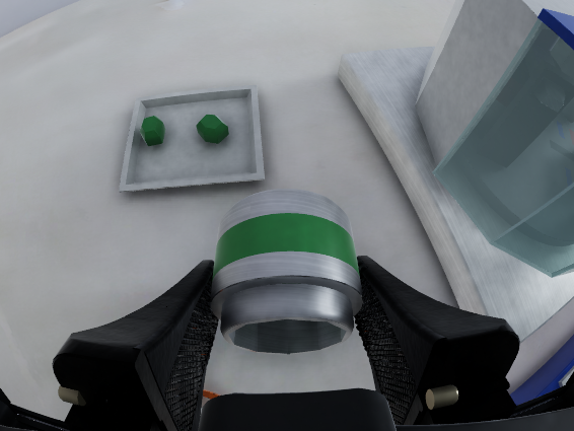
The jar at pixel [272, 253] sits 9.2 cm from the camera.
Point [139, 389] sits 5.2 cm from the camera.
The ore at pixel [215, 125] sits 17.9 cm from the camera.
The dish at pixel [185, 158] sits 18.4 cm from the camera.
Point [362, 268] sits 10.9 cm from the camera.
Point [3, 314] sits 13.9 cm from the camera.
